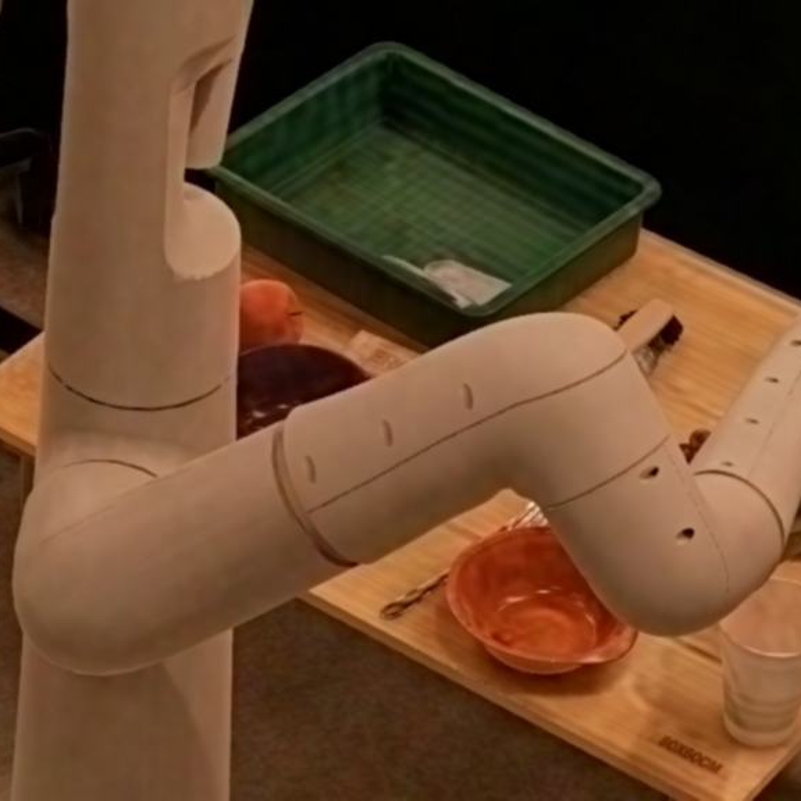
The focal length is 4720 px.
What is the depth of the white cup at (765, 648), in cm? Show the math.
Real size ≈ 13.4 cm
Endpoints: (731, 735), (793, 581)
Size in the image = √((793 − 731)² + (735 − 581)²) = 166 px
Distance from the camera = focal length × real size ÷ size in the image = 4720 × 13.4 ÷ 166 = 381.0 cm
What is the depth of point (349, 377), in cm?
401.1
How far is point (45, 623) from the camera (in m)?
3.29
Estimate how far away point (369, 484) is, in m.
3.15
